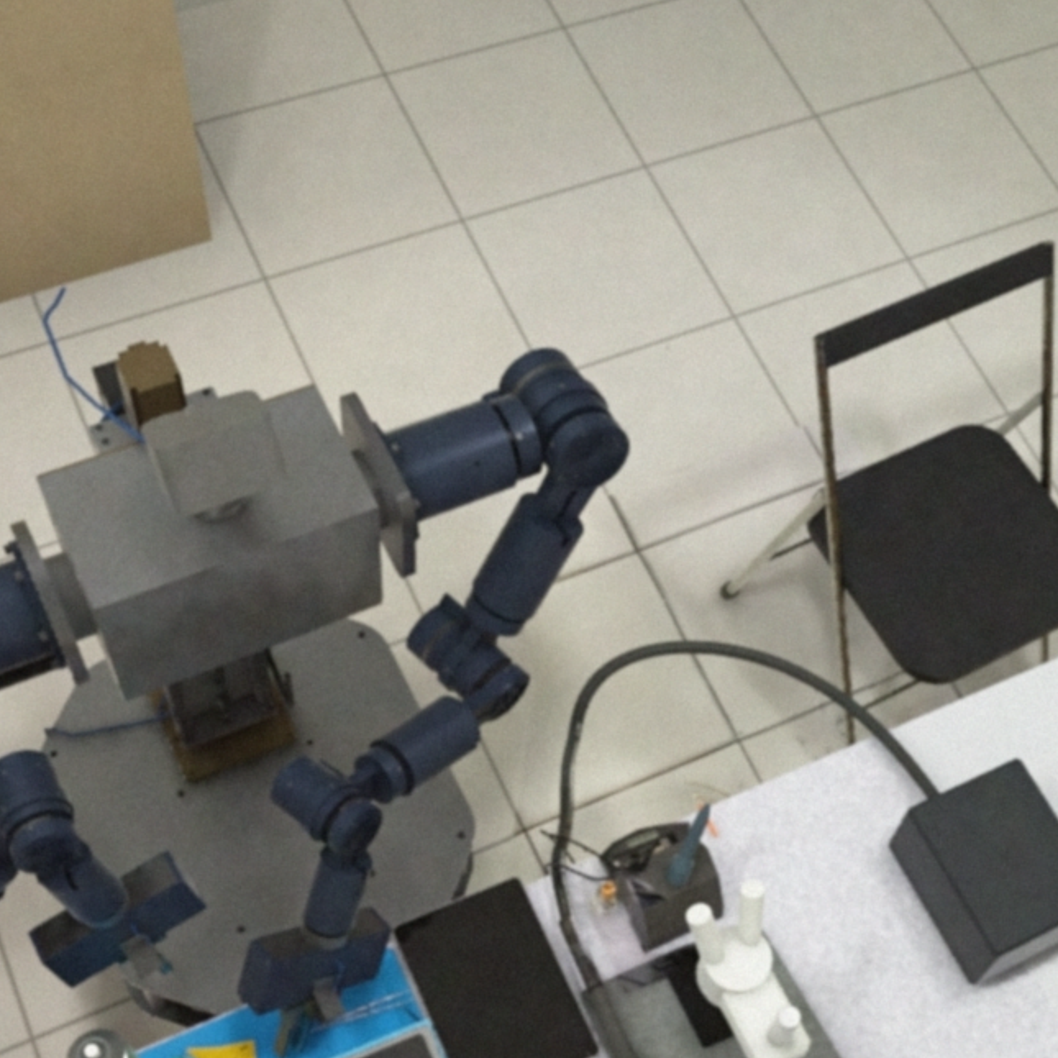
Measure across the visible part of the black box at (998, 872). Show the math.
True size ≈ 22.8 cm
Opposite edges: (949, 789), (1044, 949)
Apparent size = √((1044 - 949)² + (949 - 789)²) = 186 px
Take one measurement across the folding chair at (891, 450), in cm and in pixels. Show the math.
True size ≈ 59.1 cm
Opposite edges: (871, 311), (927, 684)
Apparent size = √((927 - 871)² + (684 - 311)²) = 377 px
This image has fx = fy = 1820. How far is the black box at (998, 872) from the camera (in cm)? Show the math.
Depth = focal length × true size / apparent size = 1820 × 22.8 / 186 = 223.1 cm
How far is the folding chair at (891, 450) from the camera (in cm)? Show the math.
Depth = focal length × true size / apparent size = 1820 × 59.1 / 377 = 285.3 cm
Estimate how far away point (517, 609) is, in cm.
206.1
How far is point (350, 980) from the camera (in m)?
2.036
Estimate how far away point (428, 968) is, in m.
2.148
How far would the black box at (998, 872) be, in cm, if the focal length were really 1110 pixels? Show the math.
Depth = focal length × true size / apparent size = 1110 × 22.8 / 186 = 136.1 cm
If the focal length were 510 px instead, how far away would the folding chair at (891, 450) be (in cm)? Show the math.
Depth = focal length × true size / apparent size = 510 × 59.1 / 377 = 79.9 cm
